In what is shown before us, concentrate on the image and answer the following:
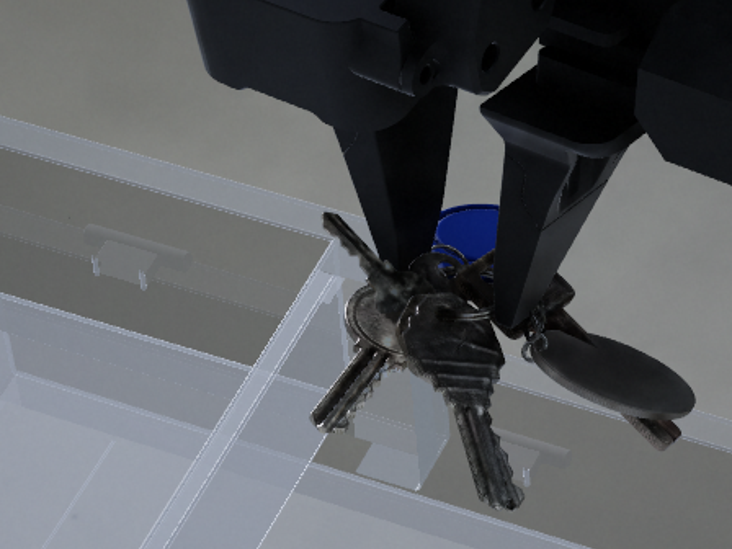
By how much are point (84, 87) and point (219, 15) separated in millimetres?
548

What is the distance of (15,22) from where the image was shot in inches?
53.47

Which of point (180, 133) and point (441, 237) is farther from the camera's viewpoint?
point (180, 133)

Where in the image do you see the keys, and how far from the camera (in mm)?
(397, 322), 885 mm

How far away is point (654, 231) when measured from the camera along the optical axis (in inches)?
50.05

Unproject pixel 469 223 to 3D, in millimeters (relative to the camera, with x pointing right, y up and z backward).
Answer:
(24, 12, -930)

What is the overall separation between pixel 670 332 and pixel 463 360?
0.365m

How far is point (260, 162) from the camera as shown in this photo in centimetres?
130.4

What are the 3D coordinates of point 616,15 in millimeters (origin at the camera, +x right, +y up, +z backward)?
(51, 53, -833)

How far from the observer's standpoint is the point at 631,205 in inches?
50.38

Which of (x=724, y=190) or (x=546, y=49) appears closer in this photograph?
(x=546, y=49)

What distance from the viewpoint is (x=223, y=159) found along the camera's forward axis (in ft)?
4.287

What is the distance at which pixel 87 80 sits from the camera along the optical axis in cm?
133.6

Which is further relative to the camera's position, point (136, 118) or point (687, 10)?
point (136, 118)

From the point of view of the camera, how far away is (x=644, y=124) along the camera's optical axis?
807mm

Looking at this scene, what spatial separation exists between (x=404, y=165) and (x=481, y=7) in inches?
4.98

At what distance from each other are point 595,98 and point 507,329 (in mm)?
80

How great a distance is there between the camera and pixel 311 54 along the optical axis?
78.1cm
